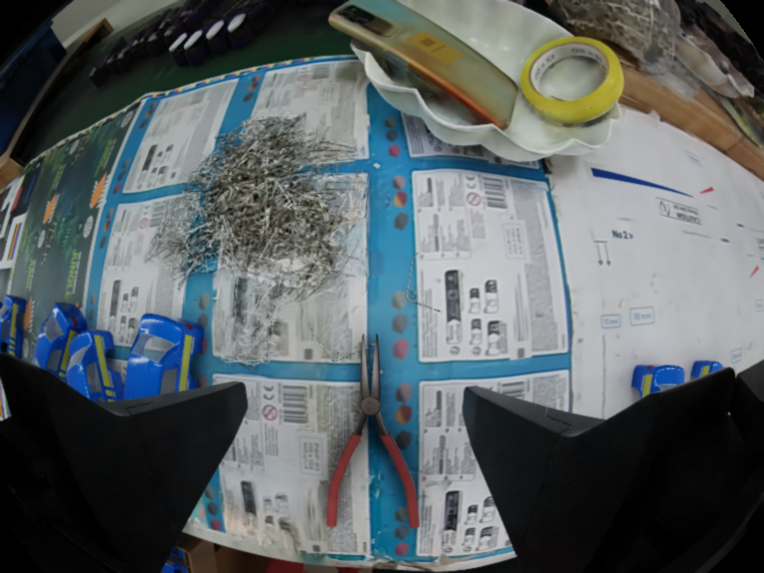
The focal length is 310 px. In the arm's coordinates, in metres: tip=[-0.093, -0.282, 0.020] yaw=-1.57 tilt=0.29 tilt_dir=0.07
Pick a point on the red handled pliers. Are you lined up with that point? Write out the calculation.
Red handled pliers: pixel (372, 404)
Where the gripper would land: (367, 381)
Error right in the image ≈ 0.003 m
Error up in the image ≈ -0.013 m
Image right, in the arm's axes = (cos(yaw), sin(yaw)) = (cos(-1.57), sin(-1.57)) = (0.001, -1.000)
Image up, in the arm's axes = (-sin(yaw), cos(yaw)) = (1.000, 0.001)
Move = error right * image right + error up * image up = 0.003 * (0.001, -1.000) + (-0.013) * (1.000, 0.001) = (-0.013, -0.003) m
New position = tip + move = (-0.093, -0.282) + (-0.013, -0.003) = (-0.106, -0.285) m
Length of the move = sqrt((-0.013)^2 + (-0.003)^2) = 0.013 m
Lined up (within 0.02 m)? 0.013 < 0.02, so yes
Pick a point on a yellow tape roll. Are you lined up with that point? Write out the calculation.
Yellow tape roll: pixel (580, 114)
Where the gripper would land: (367, 381)
Error right in the image ≈ 0.170 m
Error up in the image ≈ 0.194 m
Image right, in the arm's axes = (cos(yaw), sin(yaw)) = (cos(-1.57), sin(-1.57)) = (0.001, -1.000)
Image up, in the arm's axes = (-sin(yaw), cos(yaw)) = (1.000, 0.001)
Move = error right * image right + error up * image up = 0.170 * (0.001, -1.000) + 0.194 * (1.000, 0.001) = (0.194, -0.170) m
New position = tip + move = (-0.093, -0.282) + (0.194, -0.170) = (0.101, -0.452) m
Length of the move = sqrt(0.194^2 + (-0.170)^2) = 0.258 m
Lined up (within 0.02 m)? 0.258 >= 0.02, so no
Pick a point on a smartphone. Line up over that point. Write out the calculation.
Smartphone: pixel (398, 30)
Where the gripper would land: (367, 381)
Error right in the image ≈ 0.021 m
Error up in the image ≈ 0.243 m
Image right, in the arm's axes = (cos(yaw), sin(yaw)) = (cos(-1.57), sin(-1.57)) = (0.001, -1.000)
Image up, in the arm's axes = (-sin(yaw), cos(yaw)) = (1.000, 0.001)
Move = error right * image right + error up * image up = 0.021 * (0.001, -1.000) + 0.243 * (1.000, 0.001) = (0.243, -0.021) m
New position = tip + move = (-0.093, -0.282) + (0.243, -0.021) = (0.150, -0.303) m
Length of the move = sqrt(0.243^2 + (-0.021)^2) = 0.244 m
Lined up before moving (within 0.02 m)? 0.244 >= 0.02, so no
